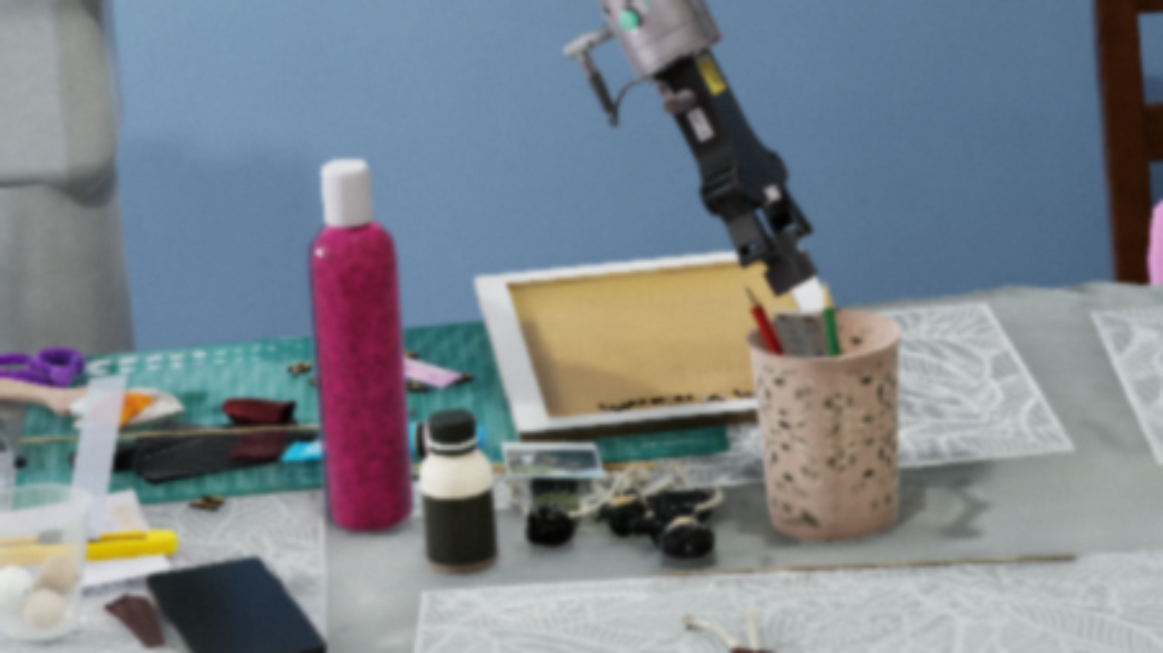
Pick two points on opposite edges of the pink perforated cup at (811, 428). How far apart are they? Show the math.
Actual size ≈ 8.2 cm
Endpoints: (761, 435), (897, 417)
Apparent size = √((897 - 761)² + (435 - 417)²) = 137 px
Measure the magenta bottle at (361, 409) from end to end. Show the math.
Actual size ≈ 19.5 cm
Endpoints: (349, 226), (370, 531)
Apparent size = √((370 - 349)² + (531 - 226)²) = 306 px
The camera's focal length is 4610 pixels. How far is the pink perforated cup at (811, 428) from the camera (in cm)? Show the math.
Depth = focal length · actual size / apparent size = 4610 · 8.2 / 137 = 275.9 cm
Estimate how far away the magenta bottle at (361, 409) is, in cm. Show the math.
Depth = focal length · actual size / apparent size = 4610 · 19.5 / 306 = 293.8 cm
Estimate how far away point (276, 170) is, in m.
3.73
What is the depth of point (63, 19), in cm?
323.0
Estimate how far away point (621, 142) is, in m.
3.74
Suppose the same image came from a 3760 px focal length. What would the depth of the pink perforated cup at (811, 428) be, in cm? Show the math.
Depth = focal length · actual size / apparent size = 3760 · 8.2 / 137 = 225.1 cm
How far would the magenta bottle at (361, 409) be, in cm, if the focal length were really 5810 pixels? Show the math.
Depth = focal length · actual size / apparent size = 5810 · 19.5 / 306 = 370.2 cm
